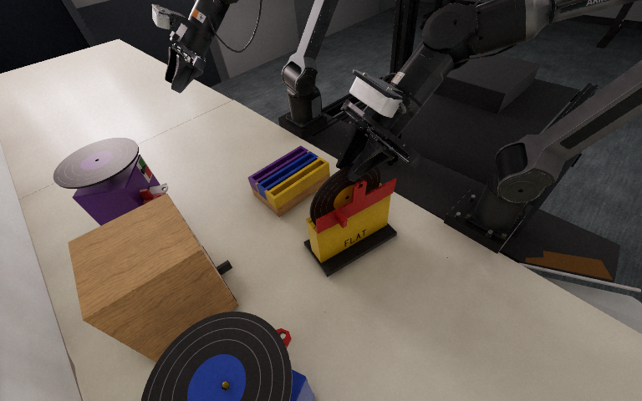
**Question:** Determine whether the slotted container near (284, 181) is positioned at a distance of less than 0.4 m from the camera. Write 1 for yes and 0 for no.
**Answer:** 0

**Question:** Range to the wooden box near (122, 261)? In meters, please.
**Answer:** It's roughly 0.41 m from the lens.

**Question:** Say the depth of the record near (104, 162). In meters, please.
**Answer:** Estimated at 0.56 m.

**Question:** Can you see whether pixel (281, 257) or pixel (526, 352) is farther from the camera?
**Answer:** Pixel (281, 257), I'd say.

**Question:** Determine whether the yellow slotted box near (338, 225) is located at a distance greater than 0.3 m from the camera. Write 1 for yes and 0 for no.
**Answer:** 1

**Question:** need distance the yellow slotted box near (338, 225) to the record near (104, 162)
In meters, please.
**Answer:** About 0.46 m apart.

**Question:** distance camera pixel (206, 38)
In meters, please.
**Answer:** That's 0.62 m.

